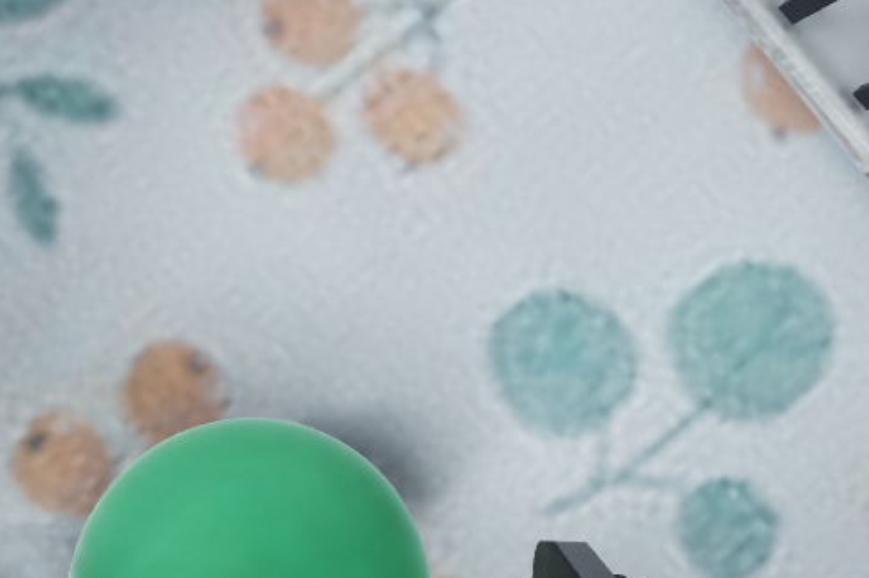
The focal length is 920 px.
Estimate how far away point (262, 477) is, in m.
0.138
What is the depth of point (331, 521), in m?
0.135
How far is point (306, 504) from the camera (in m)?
0.136
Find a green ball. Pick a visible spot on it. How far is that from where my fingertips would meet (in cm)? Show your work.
Where the fingertips would meet: pixel (262, 571), depth ≈ 15.0 cm
Green ball: pixel (300, 555), depth ≈ 13.1 cm
Forward = object depth - fingertip depth = 13.1 - 15.0 = -1.9 cm
Right of the fingertips ≈ 0.6 cm
Down from the fingertips ≈ -0.7 cm
Total distance = sqrt(forward^2 + right^2 + down^2) = sqrt((-1.9)^2 + 0.6^2 + (-0.7)^2) = 2.1 cm
